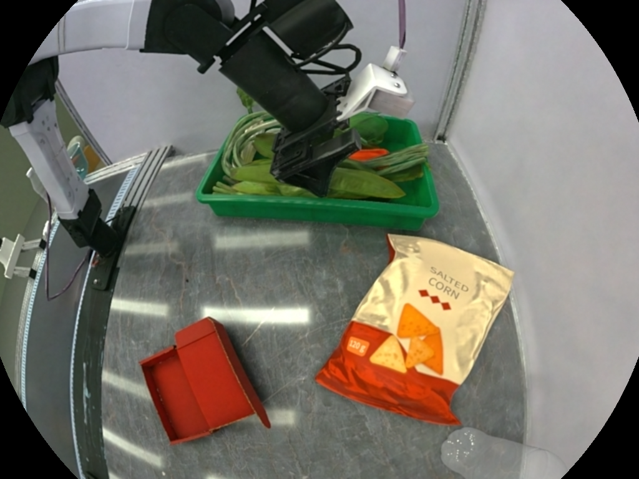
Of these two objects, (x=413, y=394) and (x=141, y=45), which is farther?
(x=413, y=394)

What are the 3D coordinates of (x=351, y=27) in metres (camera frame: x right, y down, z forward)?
(0.027, -0.180, 0.140)

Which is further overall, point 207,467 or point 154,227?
point 154,227

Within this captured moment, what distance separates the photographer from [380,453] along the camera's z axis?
198mm

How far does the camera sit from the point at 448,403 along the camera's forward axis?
0.191 m

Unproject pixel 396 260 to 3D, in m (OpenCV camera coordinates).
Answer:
(0.089, 0.024, 0.261)

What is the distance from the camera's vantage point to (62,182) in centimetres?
18.2

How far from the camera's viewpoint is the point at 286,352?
0.273 m

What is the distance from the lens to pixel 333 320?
0.291 m

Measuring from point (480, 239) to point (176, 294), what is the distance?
0.508m

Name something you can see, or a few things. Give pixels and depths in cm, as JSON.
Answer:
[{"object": "red box", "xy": [200, 405], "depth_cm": 21.4}]

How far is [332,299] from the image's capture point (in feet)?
1.003

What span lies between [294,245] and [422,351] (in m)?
0.229

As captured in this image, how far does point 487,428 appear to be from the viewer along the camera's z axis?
190 millimetres

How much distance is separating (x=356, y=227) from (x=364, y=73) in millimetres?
226

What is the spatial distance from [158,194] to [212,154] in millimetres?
156

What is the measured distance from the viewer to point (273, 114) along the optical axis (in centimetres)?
20.6

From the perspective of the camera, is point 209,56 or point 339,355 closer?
point 209,56
